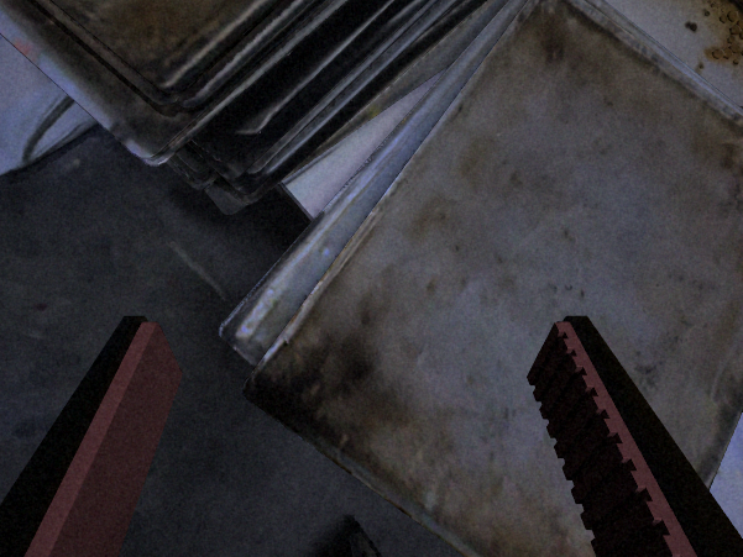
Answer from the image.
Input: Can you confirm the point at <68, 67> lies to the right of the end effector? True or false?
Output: false
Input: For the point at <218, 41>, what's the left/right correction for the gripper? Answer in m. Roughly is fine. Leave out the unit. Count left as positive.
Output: +0.07
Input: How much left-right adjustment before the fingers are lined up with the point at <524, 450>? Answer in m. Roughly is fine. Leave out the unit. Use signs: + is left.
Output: -0.12
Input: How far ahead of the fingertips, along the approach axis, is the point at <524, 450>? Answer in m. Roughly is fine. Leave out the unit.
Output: 0.06
